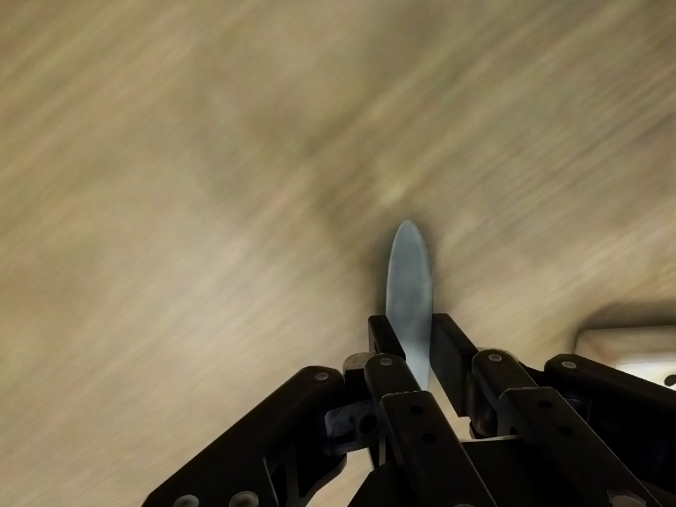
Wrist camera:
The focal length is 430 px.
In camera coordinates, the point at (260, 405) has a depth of 0.102 meters.
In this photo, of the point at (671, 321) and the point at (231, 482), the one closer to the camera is the point at (231, 482).
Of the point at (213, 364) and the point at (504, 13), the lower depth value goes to the point at (504, 13).
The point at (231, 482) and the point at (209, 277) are 0.103 meters apart.
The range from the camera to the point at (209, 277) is 0.171 meters.
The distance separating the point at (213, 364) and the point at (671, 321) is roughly 0.203 meters.
